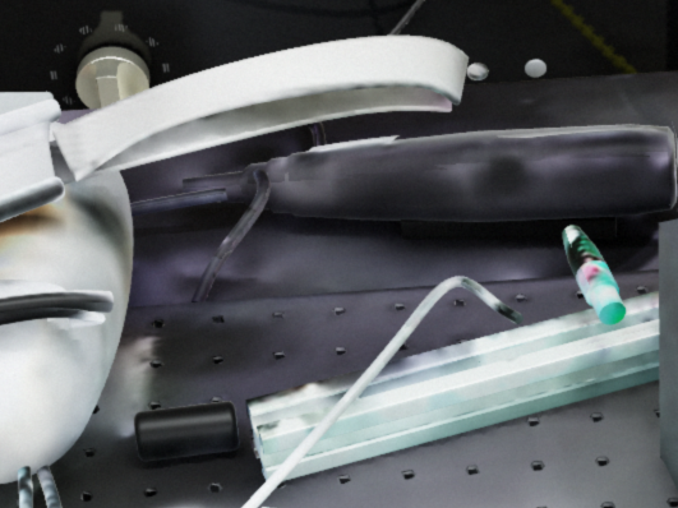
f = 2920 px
(1) The white headset at (42, 381) is less than 400 millimetres from camera, true? (yes/no)
Solution: No
(2) how far away is the surface at (88, 347) from the camera in this shot
Solution: 1138 millimetres
(3) What's the straight distance from the surface at (344, 221) over to the white headset at (42, 381)?
Solution: 220 millimetres
(4) Camera-to-surface at (30, 419) range?
Solution: 1117 millimetres
